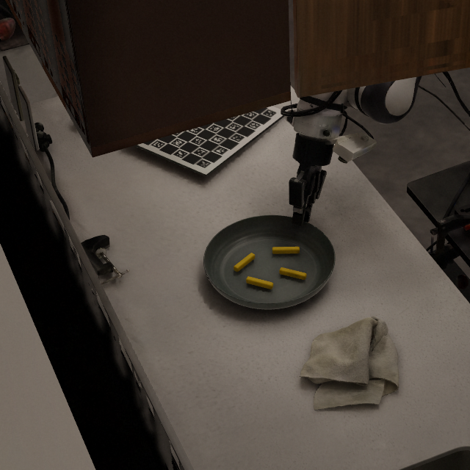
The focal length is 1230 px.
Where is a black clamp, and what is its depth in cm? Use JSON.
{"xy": [94, 244], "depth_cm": 240.0}
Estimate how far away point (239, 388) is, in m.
2.137
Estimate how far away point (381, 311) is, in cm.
226.2
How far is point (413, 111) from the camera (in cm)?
417.9
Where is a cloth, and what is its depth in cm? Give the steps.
Location: (359, 363)
Opposite edges: (313, 382), (397, 352)
Span in pixels = √((397 - 313)² + (382 - 352)²) = 89 px
True span ≈ 16.2 cm
Depth = focal length · true span / span in pixels = 1230 · 16.2 / 89 = 223.9 cm
